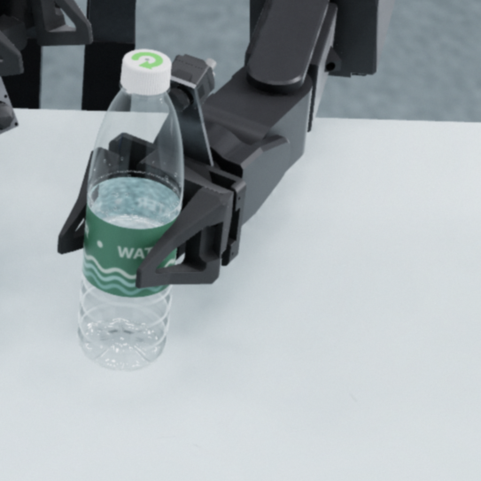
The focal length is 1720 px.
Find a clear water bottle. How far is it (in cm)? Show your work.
Position in the image: (107, 321)
Endpoints: (85, 222), (166, 231)
Apparent span = √((166 - 85)² + (231 - 222)²) = 81 px
Physical span ≈ 5.6 cm
Distance from the camera = focal length × physical span / apparent span = 1720 × 5.6 / 81 = 118.9 cm
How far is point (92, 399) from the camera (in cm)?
115.0
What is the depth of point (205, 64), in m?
1.15
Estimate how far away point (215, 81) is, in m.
2.70
